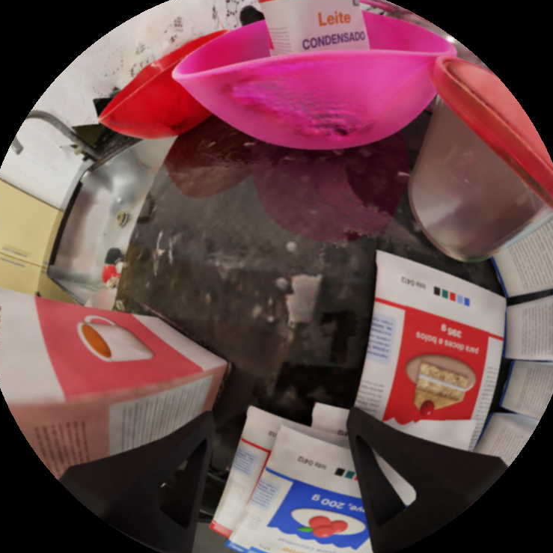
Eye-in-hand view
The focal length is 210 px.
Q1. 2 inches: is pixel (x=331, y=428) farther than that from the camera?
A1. yes

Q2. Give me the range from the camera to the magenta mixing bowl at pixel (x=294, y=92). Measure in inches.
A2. 2.5 inches

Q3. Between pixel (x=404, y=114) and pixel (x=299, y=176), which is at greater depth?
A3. pixel (x=299, y=176)

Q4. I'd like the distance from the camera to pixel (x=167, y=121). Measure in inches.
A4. 6.2 inches

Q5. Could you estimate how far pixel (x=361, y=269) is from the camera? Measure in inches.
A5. 4.5 inches

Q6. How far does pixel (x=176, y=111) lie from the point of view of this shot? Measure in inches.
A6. 5.9 inches

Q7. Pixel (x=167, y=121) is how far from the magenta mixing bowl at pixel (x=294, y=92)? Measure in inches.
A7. 7.2 inches

